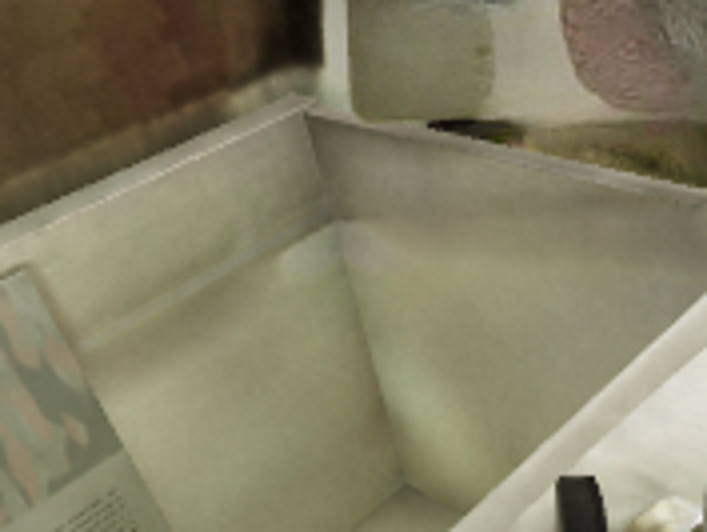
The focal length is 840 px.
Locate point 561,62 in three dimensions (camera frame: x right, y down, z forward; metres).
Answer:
(0.111, -0.103, 0.440)

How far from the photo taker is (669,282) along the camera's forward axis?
1.289 ft

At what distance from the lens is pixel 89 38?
0.612 meters

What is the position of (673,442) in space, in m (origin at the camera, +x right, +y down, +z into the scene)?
(0.080, 0.043, 0.195)

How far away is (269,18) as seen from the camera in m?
0.688

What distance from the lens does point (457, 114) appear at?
484mm

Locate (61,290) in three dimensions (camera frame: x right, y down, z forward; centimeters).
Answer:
(-15.6, 1.7, 50.7)

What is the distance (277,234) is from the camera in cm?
59.0

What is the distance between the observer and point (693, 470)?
18.5 cm

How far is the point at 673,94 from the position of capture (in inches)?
16.90

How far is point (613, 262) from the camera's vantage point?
41.7cm

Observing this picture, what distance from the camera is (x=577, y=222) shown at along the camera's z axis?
425mm
